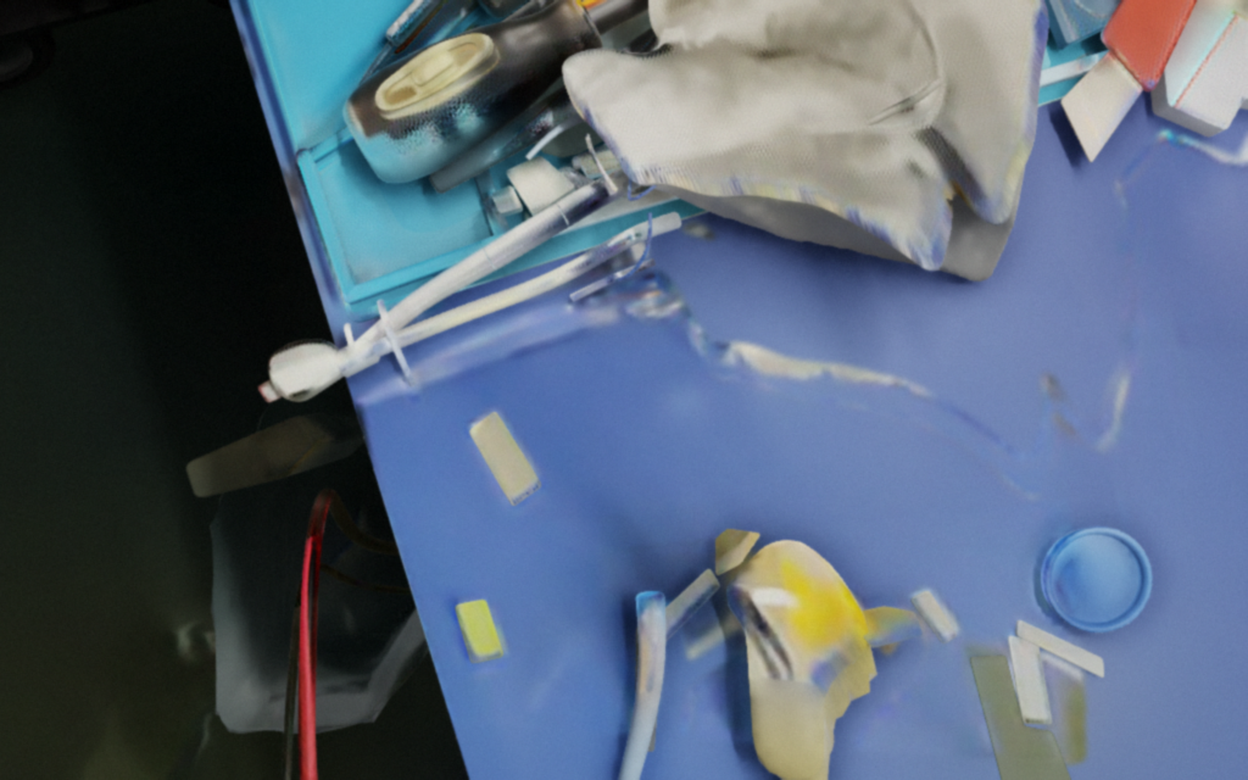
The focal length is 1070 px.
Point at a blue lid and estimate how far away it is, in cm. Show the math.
Position in the image: (1107, 566)
Opposite edges: (1040, 579), (1151, 579)
Size in pixels = 1151 − 1040 = 111 px
Physical size ≈ 3.1 cm
Distance from the camera = focal length × physical size / size in pixels = 1070 × 3.1 / 111 = 29.9 cm
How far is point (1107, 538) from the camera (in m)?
0.305
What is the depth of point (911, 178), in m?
0.266
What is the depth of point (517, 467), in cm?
30.7
